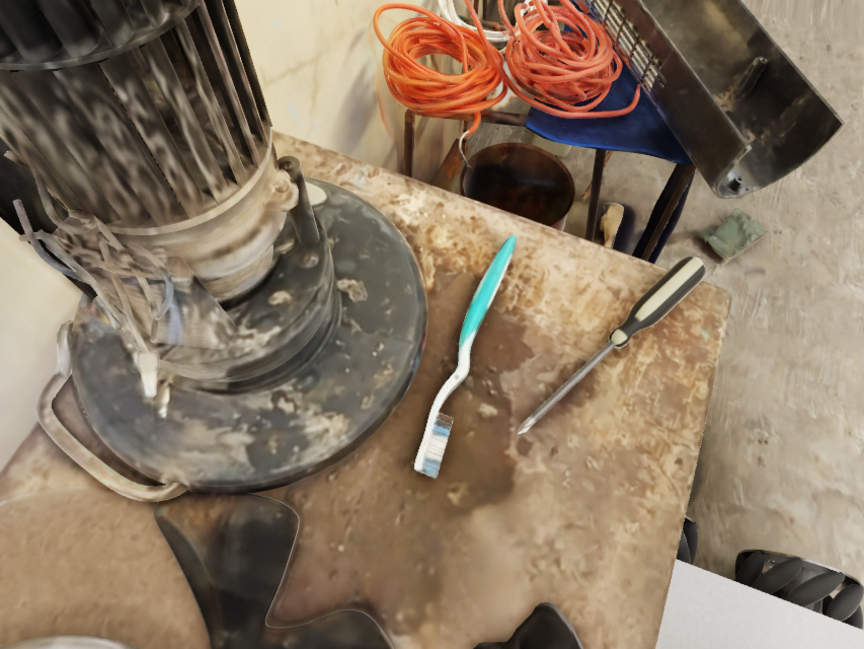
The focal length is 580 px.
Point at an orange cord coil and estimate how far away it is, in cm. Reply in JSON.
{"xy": [419, 42], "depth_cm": 77.0}
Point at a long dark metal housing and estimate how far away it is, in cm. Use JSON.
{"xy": [715, 89], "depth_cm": 72.8}
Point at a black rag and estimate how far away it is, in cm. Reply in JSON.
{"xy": [216, 538], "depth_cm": 33.3}
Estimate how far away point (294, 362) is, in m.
0.37
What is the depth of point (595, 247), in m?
0.44
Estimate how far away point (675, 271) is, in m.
0.41
